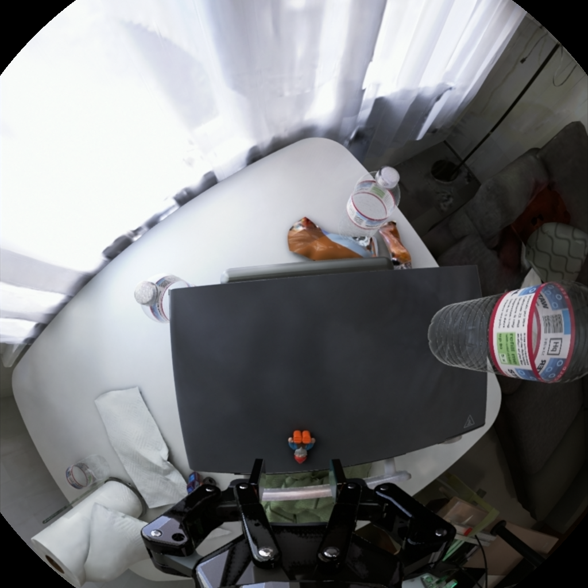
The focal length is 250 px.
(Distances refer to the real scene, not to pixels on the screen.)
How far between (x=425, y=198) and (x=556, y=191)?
783mm

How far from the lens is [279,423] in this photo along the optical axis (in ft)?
0.72

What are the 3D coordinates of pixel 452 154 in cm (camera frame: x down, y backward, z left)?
(-97.8, -134.0, -111.1)

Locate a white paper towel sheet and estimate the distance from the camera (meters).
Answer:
(132, 420), 0.398 meters

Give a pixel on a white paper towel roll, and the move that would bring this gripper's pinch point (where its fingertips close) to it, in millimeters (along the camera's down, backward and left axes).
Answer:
(119, 520), offset (289, -90, 327)

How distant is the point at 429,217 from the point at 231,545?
1.54 m

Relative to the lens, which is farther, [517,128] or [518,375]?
[517,128]

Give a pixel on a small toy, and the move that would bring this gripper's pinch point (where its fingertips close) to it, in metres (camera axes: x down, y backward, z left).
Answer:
(304, 445), offset (0.013, -0.052, -0.007)

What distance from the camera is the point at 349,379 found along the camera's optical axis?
0.23 m

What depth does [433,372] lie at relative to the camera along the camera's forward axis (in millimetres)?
227

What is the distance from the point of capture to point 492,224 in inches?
28.00

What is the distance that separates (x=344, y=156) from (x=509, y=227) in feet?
3.03

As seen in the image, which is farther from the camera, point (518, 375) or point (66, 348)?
point (66, 348)

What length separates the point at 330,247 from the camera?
42.1 cm

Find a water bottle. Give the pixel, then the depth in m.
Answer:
[553, 332], 0.081 m

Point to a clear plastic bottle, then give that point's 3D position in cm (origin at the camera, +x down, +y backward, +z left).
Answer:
(93, 473), at (39.1, -32.3, 43.7)

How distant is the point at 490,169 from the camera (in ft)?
3.77

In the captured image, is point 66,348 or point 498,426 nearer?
point 66,348

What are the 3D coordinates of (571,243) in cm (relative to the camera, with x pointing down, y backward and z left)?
(-21.3, -57.4, -116.2)

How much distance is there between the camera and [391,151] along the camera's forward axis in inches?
43.05

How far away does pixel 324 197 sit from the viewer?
1.532 ft

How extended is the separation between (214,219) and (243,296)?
0.29 metres
